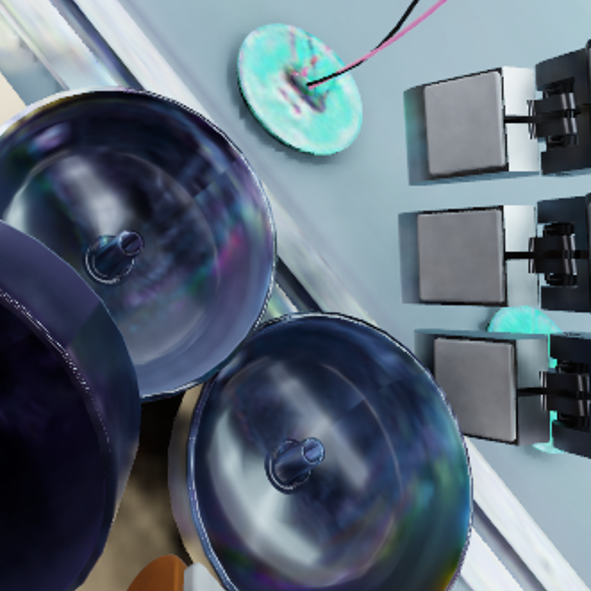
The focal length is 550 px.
Which is nearer to us in this shot, the point at <363, 402> or the green disc @ <315, 102>? point at <363, 402>
How much more remote from the camera is the point at <502, 63> than the dark round container @ <324, 527> (cm)? Digits only. 15.8
Which sits in front relative to the camera, the point at <95, 100> or the point at <420, 152>? point at <95, 100>
